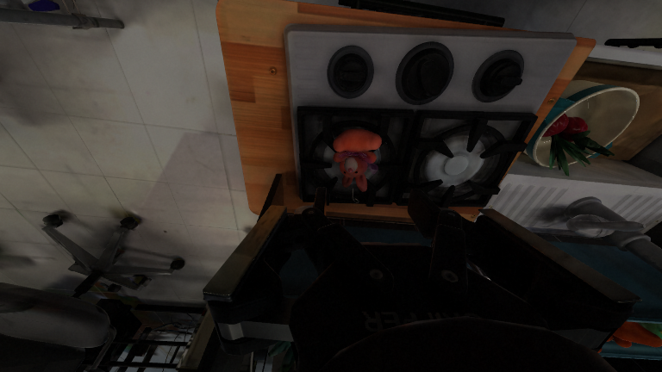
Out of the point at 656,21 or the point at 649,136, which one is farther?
the point at 656,21

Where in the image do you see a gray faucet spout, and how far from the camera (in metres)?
(654,255), 0.258 metres

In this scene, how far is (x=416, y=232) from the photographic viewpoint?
305 mm

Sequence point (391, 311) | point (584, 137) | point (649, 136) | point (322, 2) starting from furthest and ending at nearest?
point (322, 2), point (649, 136), point (584, 137), point (391, 311)

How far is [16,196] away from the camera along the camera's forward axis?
1.083m

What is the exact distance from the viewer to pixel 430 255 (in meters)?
0.090

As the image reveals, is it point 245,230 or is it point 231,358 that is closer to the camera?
point 231,358

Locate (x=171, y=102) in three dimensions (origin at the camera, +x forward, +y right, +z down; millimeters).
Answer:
(801, -628, -330)

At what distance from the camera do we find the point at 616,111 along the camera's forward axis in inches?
11.90

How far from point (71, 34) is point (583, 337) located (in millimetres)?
1258

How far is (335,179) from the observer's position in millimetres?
275

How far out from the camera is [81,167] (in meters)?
0.976

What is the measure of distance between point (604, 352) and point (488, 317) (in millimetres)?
412

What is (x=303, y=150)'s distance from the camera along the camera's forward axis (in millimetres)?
262

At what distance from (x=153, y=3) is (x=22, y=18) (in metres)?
0.298

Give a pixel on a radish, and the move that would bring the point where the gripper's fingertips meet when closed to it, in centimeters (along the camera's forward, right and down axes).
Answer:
(575, 124), offset (14.6, 35.0, -10.2)

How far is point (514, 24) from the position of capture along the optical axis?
656 millimetres

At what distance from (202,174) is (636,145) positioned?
4.407ft

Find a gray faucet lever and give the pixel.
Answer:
(587, 221)

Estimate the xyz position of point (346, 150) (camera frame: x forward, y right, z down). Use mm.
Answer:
(233, 18, -41)
